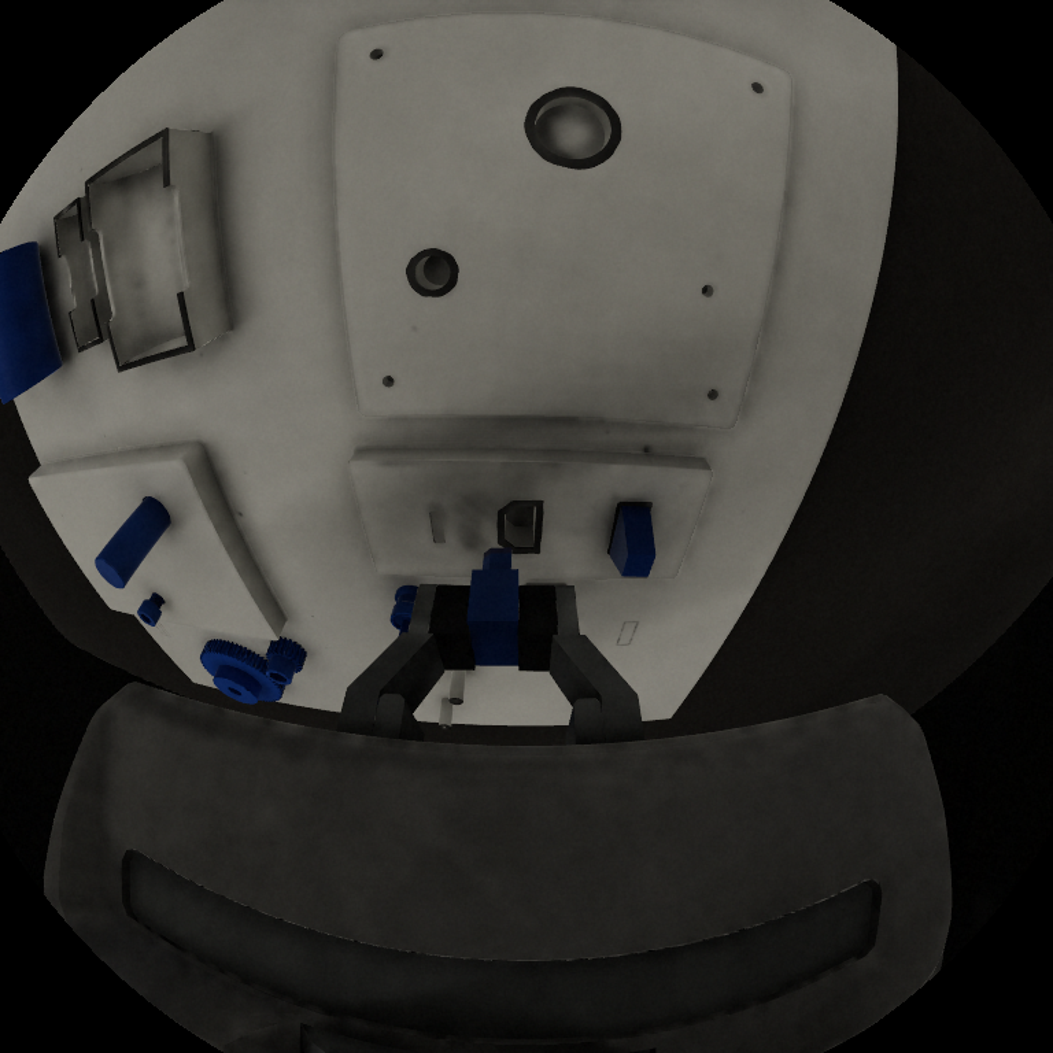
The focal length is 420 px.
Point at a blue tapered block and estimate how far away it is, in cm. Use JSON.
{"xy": [638, 554], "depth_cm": 12.3}
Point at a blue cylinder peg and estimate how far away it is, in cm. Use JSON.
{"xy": [121, 564], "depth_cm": 9.9}
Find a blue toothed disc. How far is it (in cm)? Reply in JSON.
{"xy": [244, 687], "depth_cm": 20.5}
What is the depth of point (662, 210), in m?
0.075
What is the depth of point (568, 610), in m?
0.099
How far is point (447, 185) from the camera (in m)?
0.072
